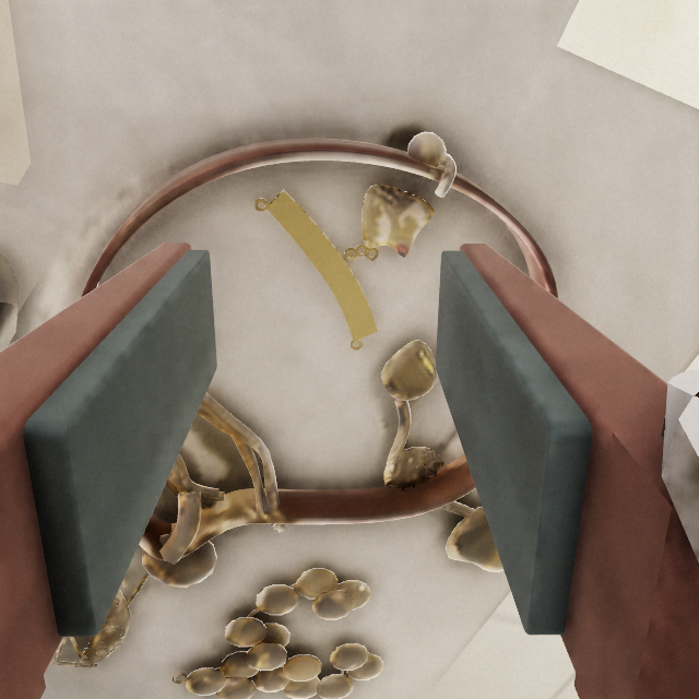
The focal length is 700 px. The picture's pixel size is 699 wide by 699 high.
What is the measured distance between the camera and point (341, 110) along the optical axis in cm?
14.8

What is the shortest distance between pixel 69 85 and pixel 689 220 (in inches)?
5.69

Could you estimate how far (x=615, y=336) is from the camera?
0.610 feet

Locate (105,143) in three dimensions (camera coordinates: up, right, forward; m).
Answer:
(0.042, -0.050, 0.144)

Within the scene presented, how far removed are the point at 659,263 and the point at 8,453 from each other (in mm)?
167

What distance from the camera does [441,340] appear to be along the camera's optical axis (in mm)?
105

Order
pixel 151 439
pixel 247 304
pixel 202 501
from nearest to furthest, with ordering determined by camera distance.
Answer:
pixel 151 439 < pixel 247 304 < pixel 202 501

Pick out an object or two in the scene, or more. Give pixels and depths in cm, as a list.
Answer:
- reddish-brown choker [167,559]: 18.1 cm
- gold bar pendant [299,232]: 15.7 cm

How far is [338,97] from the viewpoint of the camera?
146 millimetres

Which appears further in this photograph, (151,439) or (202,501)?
(202,501)

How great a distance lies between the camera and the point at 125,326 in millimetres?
71

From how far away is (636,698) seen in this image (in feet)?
0.14

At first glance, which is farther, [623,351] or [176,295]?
[176,295]

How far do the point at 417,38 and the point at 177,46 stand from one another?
4.8 centimetres

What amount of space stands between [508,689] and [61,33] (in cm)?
164.4

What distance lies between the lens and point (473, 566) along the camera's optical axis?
22.1 cm

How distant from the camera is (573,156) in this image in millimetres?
160

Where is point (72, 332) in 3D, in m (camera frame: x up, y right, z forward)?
(0.002, -0.026, 0.066)
